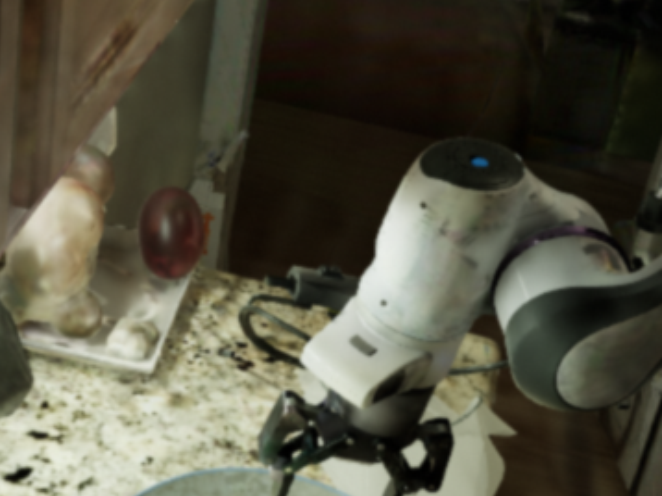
In this image, the depth of the red onion at (178, 245) is roughly 1.74 meters.
The estimated width of the red onion at (178, 245) is 0.08 meters.
The longest measurement of the red onion at (178, 245) is around 0.11 meters.
